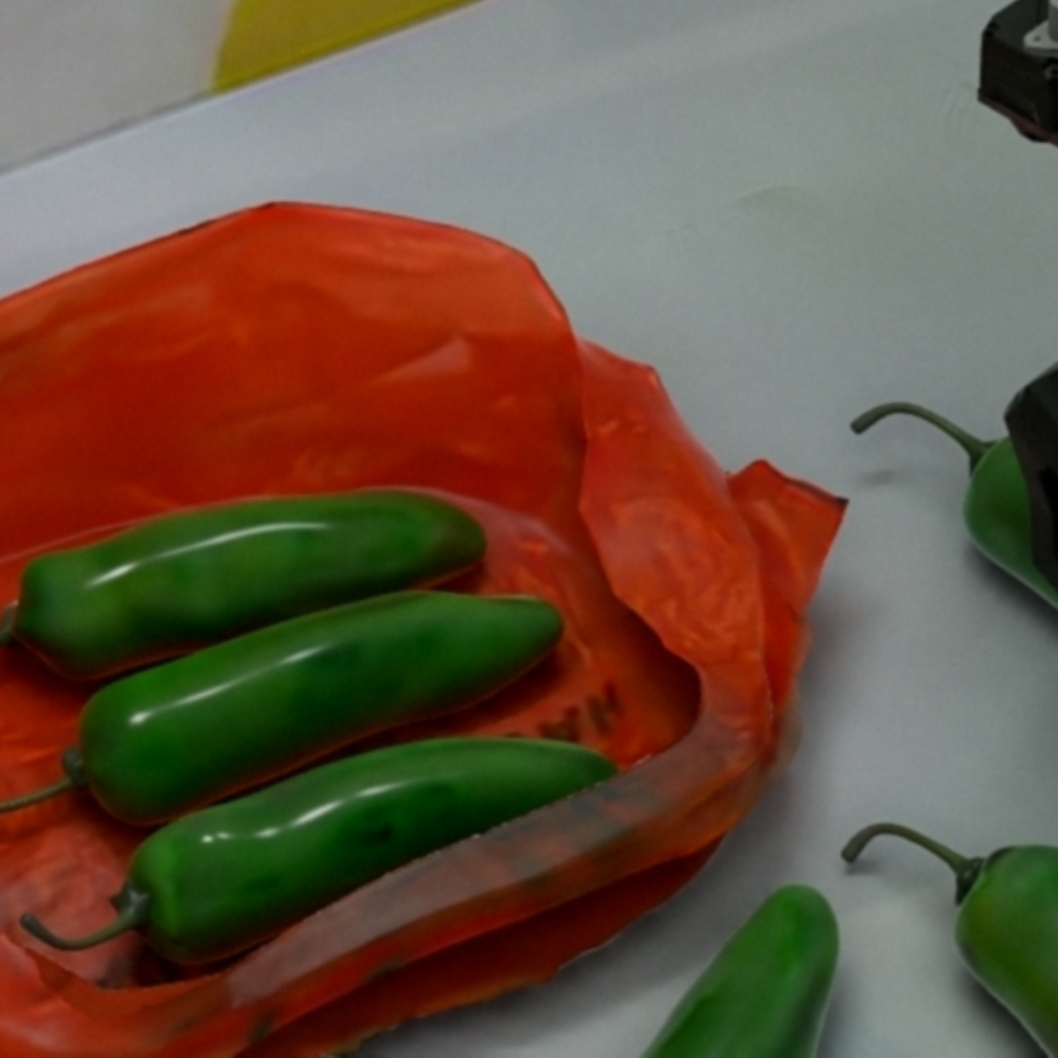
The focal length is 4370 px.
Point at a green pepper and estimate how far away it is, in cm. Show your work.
Location: (270, 697)
Edge pixels: (217, 645), (268, 780)
Size in the image = √((268 − 217)² + (780 − 645)²) = 144 px
Physical size ≈ 3.8 cm
Depth = focal length × physical size ÷ size in the image = 4370 × 3.8 ÷ 144 = 115.3 cm
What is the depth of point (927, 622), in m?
1.167
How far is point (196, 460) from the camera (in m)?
1.201
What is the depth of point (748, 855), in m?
1.120
